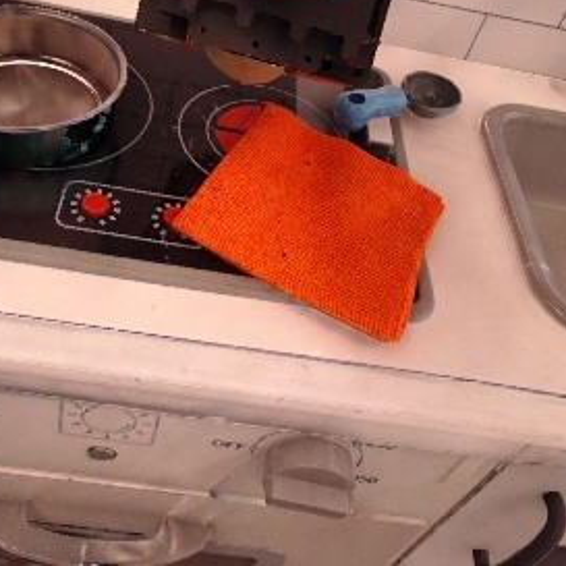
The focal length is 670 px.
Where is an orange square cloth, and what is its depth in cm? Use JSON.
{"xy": [332, 197], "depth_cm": 32.8}
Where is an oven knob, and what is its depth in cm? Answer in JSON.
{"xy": [318, 463], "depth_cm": 28.7}
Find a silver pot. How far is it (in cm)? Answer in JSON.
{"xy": [19, 83], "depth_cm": 35.0}
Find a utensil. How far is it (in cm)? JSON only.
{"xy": [432, 96], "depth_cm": 41.7}
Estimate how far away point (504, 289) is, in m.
0.32
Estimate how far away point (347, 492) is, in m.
0.30
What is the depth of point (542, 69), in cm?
47.3
